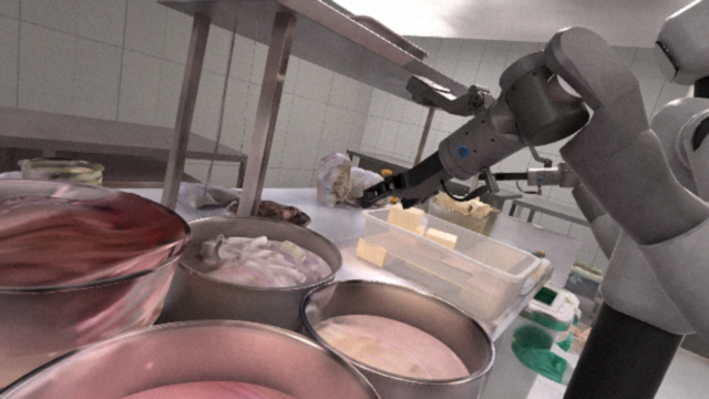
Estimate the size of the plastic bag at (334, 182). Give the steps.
Actual size ≈ 20.8 cm
Opposite edges: (334, 152), (334, 207)
Apparent size = 207 - 152 = 55 px
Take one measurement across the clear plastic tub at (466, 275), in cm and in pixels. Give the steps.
Actual size ≈ 35.1 cm
Opposite edges: (364, 229), (520, 292)
Apparent size = sqrt((520 - 364)^2 + (292 - 229)^2) = 168 px
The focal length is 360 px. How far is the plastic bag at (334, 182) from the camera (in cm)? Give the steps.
Distance = focal length * actual size / apparent size = 360 * 20.8 / 55 = 136.1 cm
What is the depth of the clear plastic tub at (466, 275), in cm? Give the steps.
Distance = focal length * actual size / apparent size = 360 * 35.1 / 168 = 75.2 cm
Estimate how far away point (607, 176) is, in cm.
31.6
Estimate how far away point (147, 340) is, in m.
0.250
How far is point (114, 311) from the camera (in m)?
0.241
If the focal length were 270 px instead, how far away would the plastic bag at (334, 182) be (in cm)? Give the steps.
Distance = focal length * actual size / apparent size = 270 * 20.8 / 55 = 102.1 cm
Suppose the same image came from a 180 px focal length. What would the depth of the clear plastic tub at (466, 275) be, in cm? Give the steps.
Distance = focal length * actual size / apparent size = 180 * 35.1 / 168 = 37.6 cm
